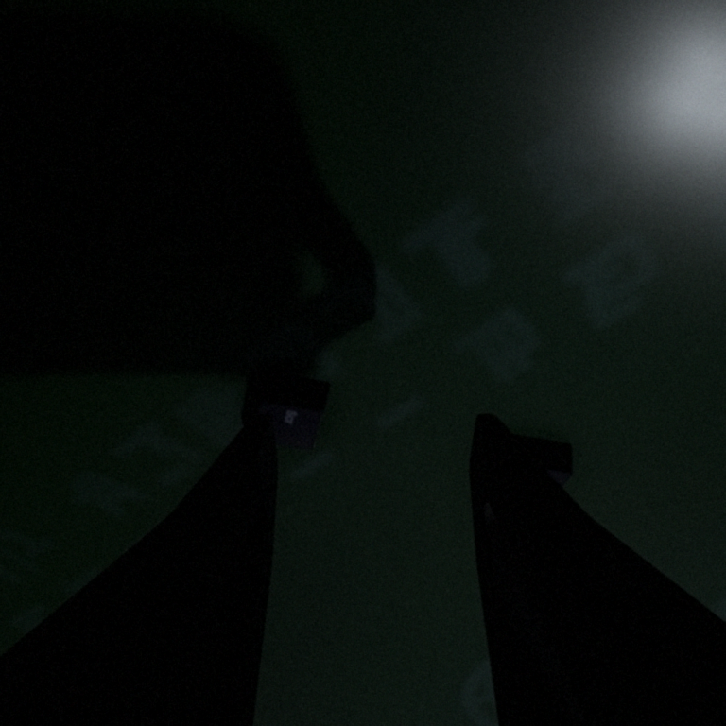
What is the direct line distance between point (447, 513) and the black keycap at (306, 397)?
The 3D distance between point (447, 513) and the black keycap at (306, 397) comes to 5.8 cm.

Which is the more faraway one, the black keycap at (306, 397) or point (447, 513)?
When the black keycap at (306, 397) and point (447, 513) are compared by camera distance, the farther is point (447, 513).

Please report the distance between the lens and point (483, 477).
The distance between the camera and point (483, 477) comes out to 10.6 cm.

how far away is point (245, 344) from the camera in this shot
The depth of point (245, 344) is 15.1 cm.

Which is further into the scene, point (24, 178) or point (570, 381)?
Ranking point (24, 178) and point (570, 381) by depth, the farther comes out as point (570, 381).

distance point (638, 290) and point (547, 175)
The distance separating point (638, 290) and point (547, 175) is roughly 3.4 cm.

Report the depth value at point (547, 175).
The estimated depth of point (547, 175) from the camera is 12.7 cm.

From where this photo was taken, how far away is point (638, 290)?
Seen from the camera, point (638, 290) lies at a depth of 14.2 cm.

